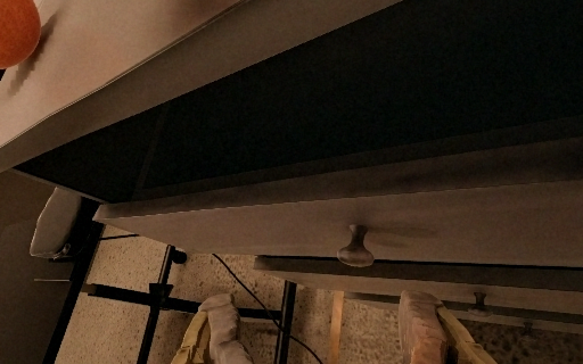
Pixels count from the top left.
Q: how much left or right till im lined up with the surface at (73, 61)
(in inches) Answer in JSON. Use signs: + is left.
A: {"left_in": 4.6}
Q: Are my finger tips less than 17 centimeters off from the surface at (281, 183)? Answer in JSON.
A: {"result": true}
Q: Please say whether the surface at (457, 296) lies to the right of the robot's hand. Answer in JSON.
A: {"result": true}
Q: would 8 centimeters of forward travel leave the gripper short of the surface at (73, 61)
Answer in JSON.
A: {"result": false}
